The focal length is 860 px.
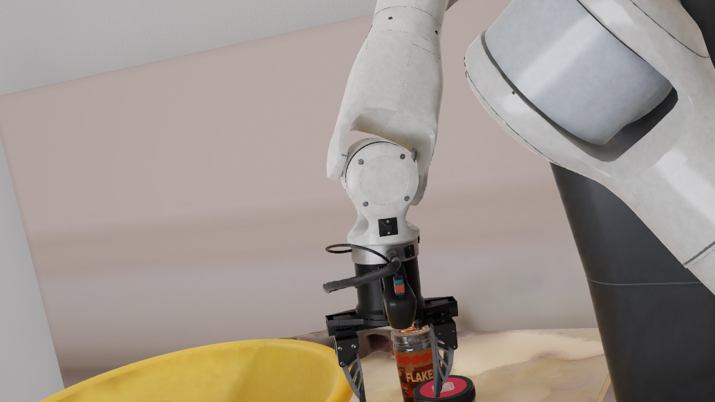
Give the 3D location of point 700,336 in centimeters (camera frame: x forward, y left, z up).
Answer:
(68.6, -27.5, -10.8)

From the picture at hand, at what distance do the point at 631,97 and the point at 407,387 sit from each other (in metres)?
0.79

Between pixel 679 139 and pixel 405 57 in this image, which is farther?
pixel 405 57

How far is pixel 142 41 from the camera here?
1888 millimetres

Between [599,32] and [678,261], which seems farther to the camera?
[678,261]

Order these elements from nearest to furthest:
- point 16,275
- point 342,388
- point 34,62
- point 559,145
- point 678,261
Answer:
point 559,145 → point 678,261 → point 342,388 → point 34,62 → point 16,275

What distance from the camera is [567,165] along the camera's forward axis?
0.54m

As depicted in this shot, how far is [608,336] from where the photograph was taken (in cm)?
73.6

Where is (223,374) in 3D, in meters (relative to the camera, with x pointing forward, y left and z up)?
(1.279, 0.200, -0.258)

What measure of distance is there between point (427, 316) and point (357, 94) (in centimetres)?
26.0

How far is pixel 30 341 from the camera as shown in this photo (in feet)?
7.46

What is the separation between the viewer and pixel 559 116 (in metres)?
0.53

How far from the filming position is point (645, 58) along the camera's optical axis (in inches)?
19.59

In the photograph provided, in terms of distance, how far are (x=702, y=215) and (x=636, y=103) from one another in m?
0.08

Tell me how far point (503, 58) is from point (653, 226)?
0.14m

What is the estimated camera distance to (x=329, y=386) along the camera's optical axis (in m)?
1.12

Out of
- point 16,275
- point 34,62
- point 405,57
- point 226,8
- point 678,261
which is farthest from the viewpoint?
point 16,275

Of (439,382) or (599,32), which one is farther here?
(439,382)

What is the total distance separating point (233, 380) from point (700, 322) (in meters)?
0.77

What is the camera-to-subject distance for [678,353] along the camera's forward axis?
2.297ft

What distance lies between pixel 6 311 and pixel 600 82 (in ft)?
6.91

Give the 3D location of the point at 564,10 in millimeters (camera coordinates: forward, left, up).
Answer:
(511, -124, 114)

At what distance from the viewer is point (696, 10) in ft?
2.00
